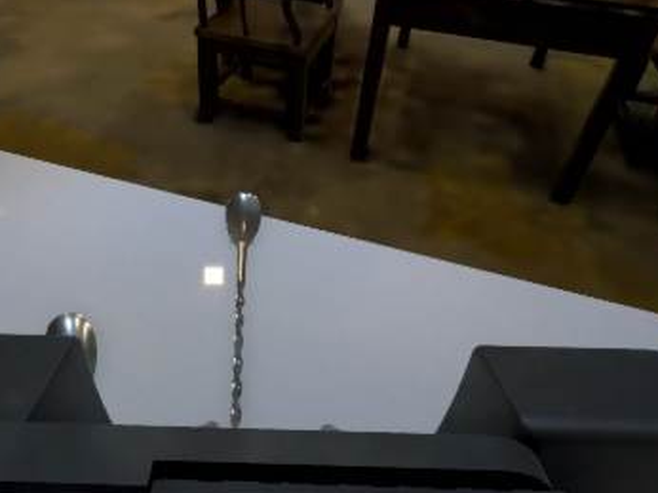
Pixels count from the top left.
which farther the table at x=546, y=0 vs the silver bar spoon at x=248, y=225: The table.
viewer distance to the horseshoe chair at x=290, y=14: 191.8 centimetres.
pixel x=385, y=273 z distance from camera: 26.8 centimetres.
